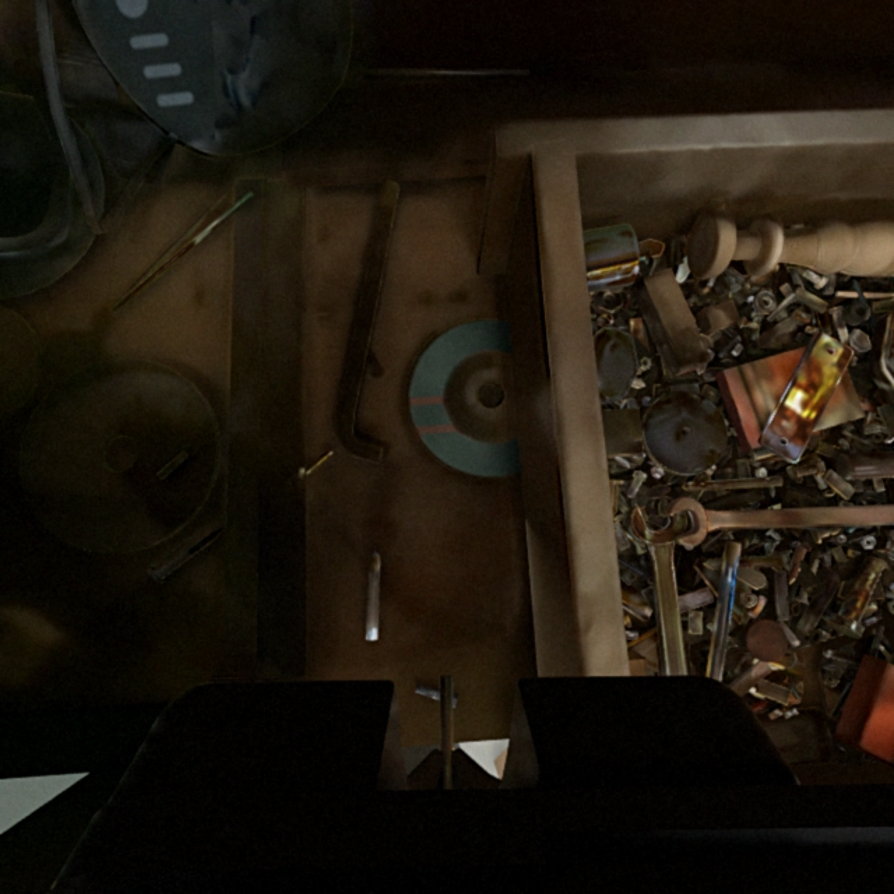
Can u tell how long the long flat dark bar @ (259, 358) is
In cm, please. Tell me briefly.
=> 30.9 cm.
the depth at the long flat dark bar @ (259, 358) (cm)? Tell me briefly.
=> Somewhere near 34.1 cm.
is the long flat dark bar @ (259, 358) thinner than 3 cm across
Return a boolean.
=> false
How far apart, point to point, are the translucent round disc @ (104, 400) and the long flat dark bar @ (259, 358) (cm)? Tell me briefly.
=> Somewhere around 9.5 cm.
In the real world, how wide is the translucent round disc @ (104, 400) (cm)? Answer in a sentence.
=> It measures about 11.9 cm.
